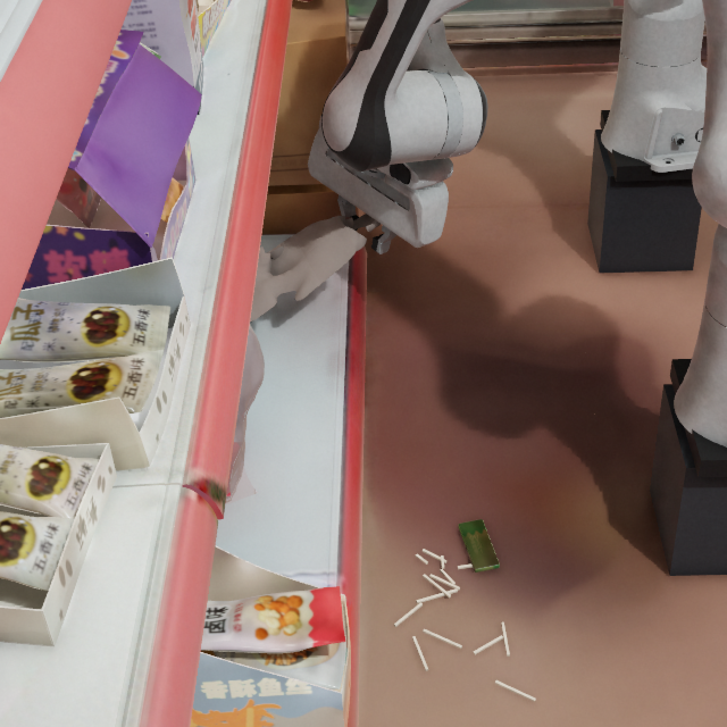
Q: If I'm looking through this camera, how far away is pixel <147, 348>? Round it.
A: 87 cm
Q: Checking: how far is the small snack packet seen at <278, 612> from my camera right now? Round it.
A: 110 cm
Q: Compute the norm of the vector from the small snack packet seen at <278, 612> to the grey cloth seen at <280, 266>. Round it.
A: 56 cm
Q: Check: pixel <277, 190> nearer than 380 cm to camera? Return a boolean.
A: True
